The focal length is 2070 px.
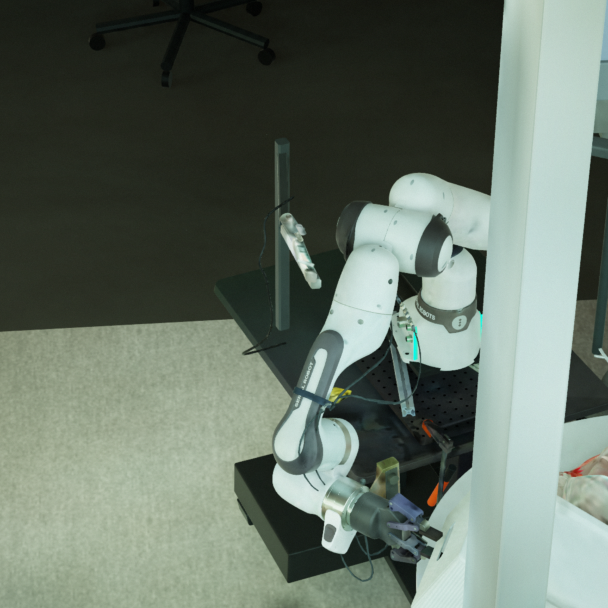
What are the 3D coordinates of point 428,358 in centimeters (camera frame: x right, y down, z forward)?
(25.3, 11.0, 421.5)

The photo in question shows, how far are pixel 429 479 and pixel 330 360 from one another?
1.309 m

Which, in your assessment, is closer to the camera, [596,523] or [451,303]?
[596,523]

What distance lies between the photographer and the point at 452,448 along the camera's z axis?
13.434ft

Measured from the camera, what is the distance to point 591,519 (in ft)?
11.856

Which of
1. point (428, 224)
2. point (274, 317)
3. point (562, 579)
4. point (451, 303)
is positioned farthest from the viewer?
point (274, 317)

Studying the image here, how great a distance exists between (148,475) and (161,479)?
38mm

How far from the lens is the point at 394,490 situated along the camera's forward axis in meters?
3.755

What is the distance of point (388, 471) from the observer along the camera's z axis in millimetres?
3725

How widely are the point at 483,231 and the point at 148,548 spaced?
1.425 m

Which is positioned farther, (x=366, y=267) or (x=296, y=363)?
(x=296, y=363)

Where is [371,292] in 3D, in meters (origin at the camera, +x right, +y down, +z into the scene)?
(0.120, -0.021, 3.666)

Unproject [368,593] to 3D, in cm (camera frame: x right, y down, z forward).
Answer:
(15.3, 67.9, 486.0)

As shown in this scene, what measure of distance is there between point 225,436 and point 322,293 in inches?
34.25

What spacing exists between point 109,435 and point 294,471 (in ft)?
5.738

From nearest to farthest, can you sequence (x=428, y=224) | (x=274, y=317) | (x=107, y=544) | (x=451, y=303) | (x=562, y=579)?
(x=562, y=579)
(x=428, y=224)
(x=451, y=303)
(x=274, y=317)
(x=107, y=544)

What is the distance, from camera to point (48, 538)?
5.015 m

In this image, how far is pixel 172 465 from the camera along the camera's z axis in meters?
5.243

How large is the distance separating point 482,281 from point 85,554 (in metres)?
1.180

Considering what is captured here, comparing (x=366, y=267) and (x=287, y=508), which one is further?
(x=287, y=508)

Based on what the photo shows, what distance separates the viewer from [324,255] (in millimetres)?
4715

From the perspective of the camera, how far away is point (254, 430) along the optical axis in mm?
5362

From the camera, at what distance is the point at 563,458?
4.108 meters
